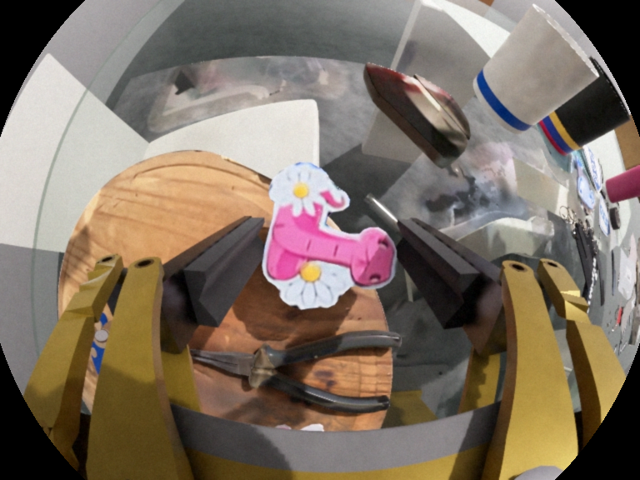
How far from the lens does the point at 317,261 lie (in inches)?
4.77

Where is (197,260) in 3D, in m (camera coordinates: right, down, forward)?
(-0.038, 0.006, 0.066)

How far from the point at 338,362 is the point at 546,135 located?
16.62 inches

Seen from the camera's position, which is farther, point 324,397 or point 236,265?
point 324,397

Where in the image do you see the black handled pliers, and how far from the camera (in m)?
(273, 357), 0.137 m

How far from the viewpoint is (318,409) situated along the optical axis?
14.4 cm

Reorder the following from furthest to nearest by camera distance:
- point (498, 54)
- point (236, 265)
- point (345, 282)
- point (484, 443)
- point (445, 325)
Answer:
point (498, 54) > point (345, 282) > point (236, 265) > point (445, 325) > point (484, 443)

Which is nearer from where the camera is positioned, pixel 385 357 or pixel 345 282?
pixel 345 282

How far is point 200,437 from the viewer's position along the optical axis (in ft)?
0.054

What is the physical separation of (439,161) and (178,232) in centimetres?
23.1

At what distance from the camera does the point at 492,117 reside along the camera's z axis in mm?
206

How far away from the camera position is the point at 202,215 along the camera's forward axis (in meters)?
0.160

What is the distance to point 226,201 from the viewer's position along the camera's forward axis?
16.2 centimetres

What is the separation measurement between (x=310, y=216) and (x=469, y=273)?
84mm

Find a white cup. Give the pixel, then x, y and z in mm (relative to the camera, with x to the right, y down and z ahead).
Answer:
[532, 93], at (228, -156, 135)

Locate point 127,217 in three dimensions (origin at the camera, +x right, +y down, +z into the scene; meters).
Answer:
(-0.174, -0.021, 0.158)

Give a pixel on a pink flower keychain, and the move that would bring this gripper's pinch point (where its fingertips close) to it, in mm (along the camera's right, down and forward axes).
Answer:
(295, 268), offset (-19, 20, -13)

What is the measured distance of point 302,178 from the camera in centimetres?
12.5

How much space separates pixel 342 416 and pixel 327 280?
11.9 centimetres

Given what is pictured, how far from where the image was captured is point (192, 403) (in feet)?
0.127
